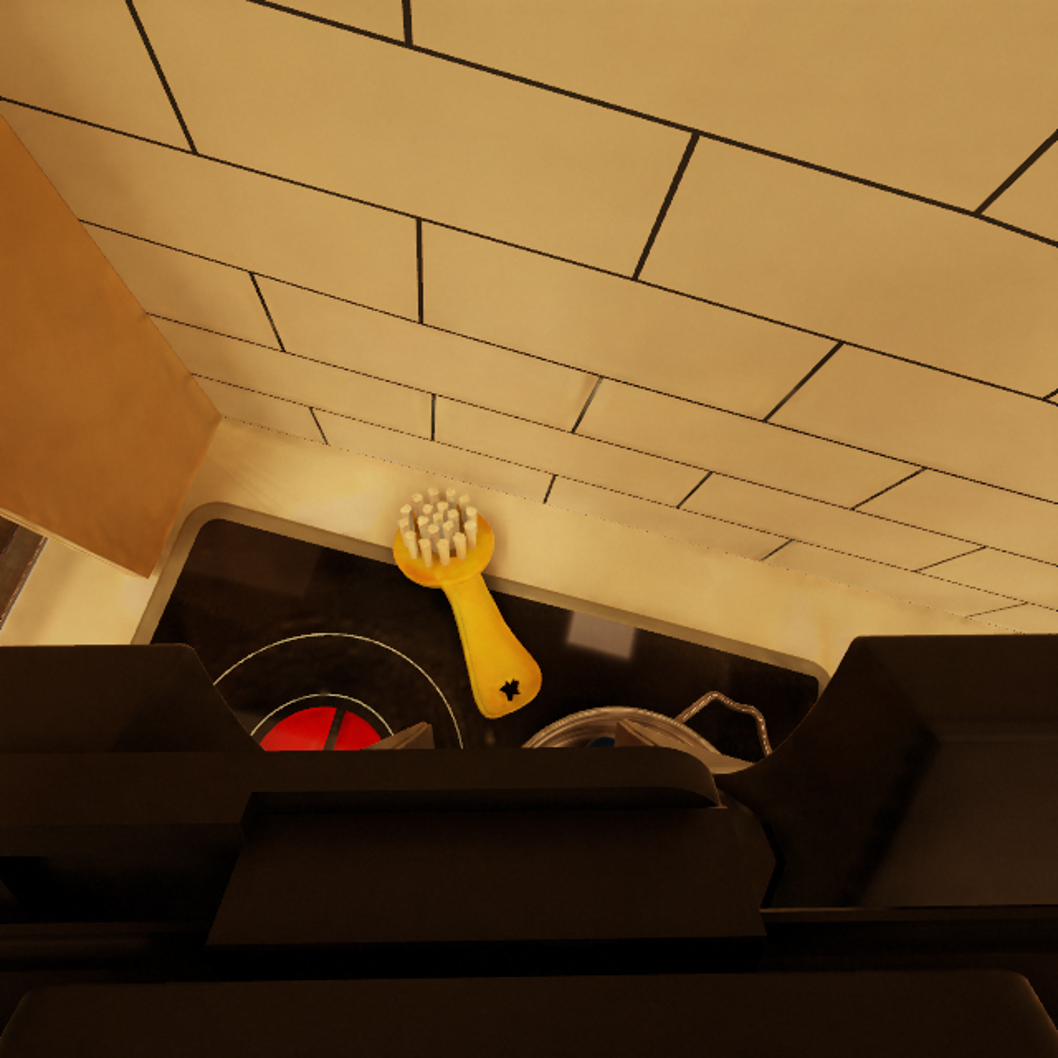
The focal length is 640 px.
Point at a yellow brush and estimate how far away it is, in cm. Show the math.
Position in the image: (458, 562)
Opposite edges: (414, 494), (530, 700)
Span in the image = √((530 − 414)² + (700 − 494)²) = 236 px
True span ≈ 9.3 cm
Distance = focal length × true span ÷ span in the image = 640 × 9.3 ÷ 236 = 25.2 cm
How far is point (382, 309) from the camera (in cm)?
17.6
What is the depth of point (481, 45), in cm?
10.2
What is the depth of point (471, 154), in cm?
12.2
